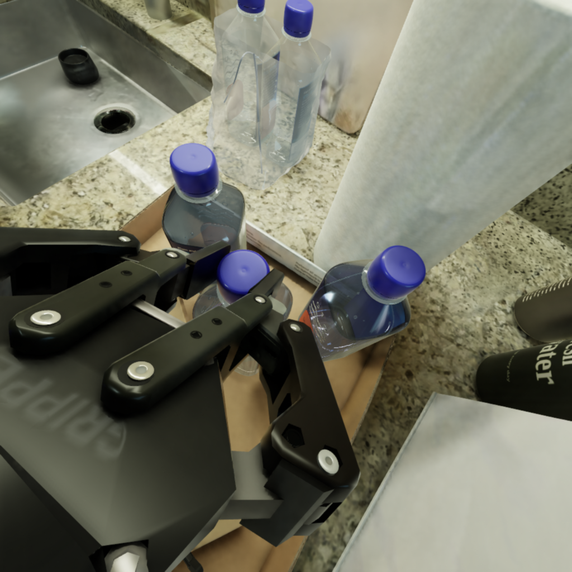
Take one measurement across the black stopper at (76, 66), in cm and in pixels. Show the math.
Physical size: about 7.1 cm
Edge pixels: (64, 73), (92, 59)
Size in the image = sqrt((92 - 64)^2 + (73 - 59)^2) = 31 px
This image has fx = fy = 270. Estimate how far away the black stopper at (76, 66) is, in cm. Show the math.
Depth = focal length * physical size / size in the image = 270 * 7.1 / 31 = 61.8 cm
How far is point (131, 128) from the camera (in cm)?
61.1
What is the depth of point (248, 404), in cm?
28.4
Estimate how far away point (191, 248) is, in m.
0.218
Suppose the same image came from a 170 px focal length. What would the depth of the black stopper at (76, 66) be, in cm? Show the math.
Depth = focal length * physical size / size in the image = 170 * 7.1 / 31 = 38.9 cm
